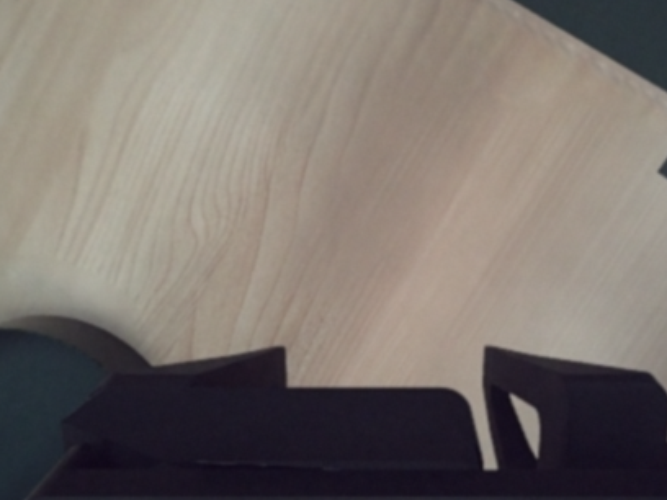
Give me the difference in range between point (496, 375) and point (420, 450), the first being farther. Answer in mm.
73

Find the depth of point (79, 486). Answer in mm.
88

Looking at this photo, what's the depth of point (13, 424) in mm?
342

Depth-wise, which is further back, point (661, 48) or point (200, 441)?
point (661, 48)

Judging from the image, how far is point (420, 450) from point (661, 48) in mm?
937

